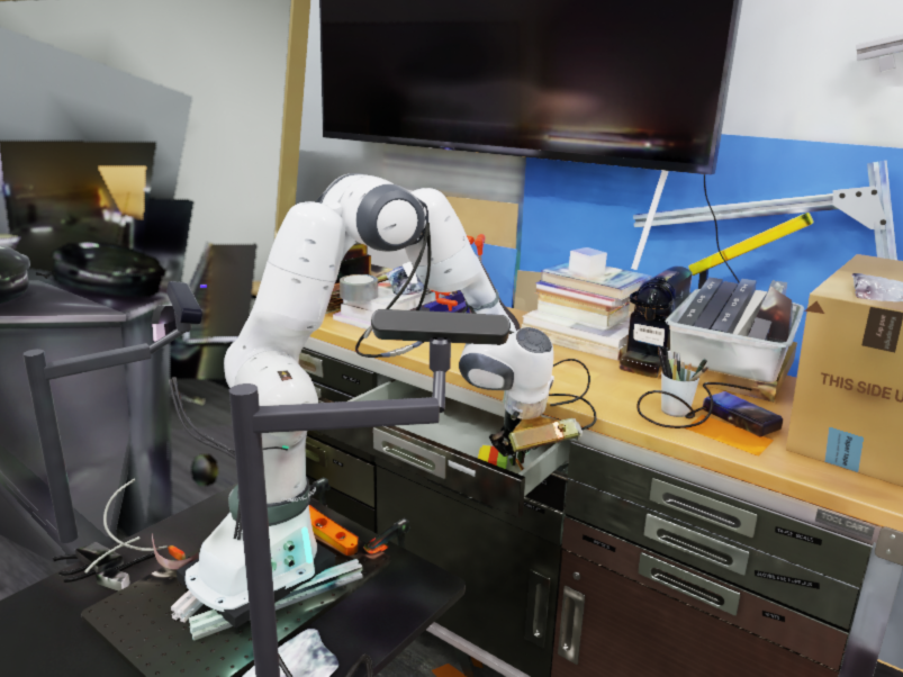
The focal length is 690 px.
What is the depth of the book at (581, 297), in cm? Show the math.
True span ≈ 23.8 cm
Endpoints: (536, 289), (625, 305)
Span in the image = √((625 - 536)² + (305 - 289)²) = 90 px
Distance = focal length × true span / span in the image = 690 × 23.8 / 90 = 182.5 cm
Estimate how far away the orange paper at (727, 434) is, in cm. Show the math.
True span ≈ 13.5 cm
Endpoints: (699, 424), (766, 448)
Span in the image = √((766 - 699)² + (448 - 424)²) = 71 px
Distance = focal length × true span / span in the image = 690 × 13.5 / 71 = 131.2 cm
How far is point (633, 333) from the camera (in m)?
1.697
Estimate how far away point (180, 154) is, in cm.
207.5
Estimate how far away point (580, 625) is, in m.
1.595
